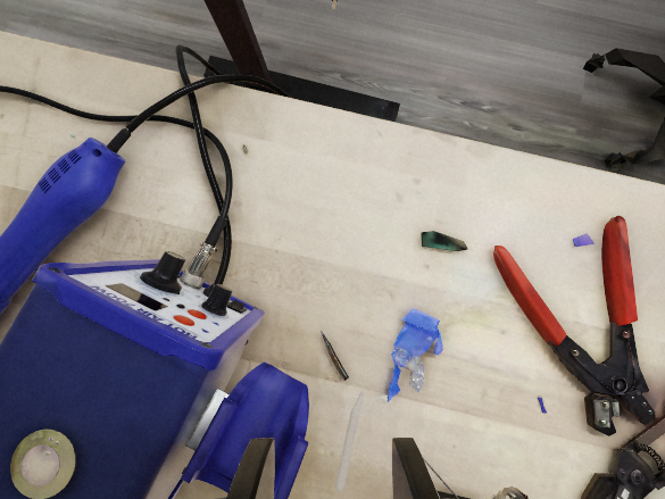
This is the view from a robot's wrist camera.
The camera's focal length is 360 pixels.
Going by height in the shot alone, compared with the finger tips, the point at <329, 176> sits higher.
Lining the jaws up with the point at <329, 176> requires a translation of 2 mm left and 139 mm up.
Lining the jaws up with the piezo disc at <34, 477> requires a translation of 127 mm left and 24 mm down.
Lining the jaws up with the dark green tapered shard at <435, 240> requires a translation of 89 mm right and 82 mm up.
